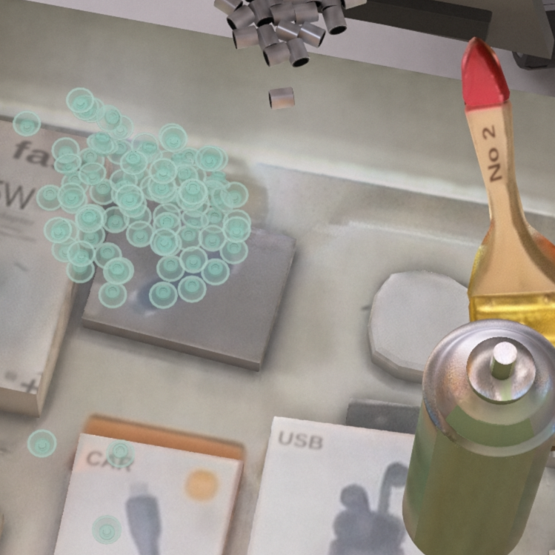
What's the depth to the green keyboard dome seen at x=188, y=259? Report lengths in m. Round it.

1.4

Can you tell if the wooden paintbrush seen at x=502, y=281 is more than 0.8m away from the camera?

Yes

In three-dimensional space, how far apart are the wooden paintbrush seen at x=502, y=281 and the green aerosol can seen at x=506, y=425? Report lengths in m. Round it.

0.2

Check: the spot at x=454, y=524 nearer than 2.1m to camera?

Yes

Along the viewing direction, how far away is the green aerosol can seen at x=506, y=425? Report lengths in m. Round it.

1.2

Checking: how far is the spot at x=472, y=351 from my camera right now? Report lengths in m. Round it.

1.2

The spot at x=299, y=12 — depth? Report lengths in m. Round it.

1.4

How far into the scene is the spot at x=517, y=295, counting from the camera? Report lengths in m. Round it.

1.4

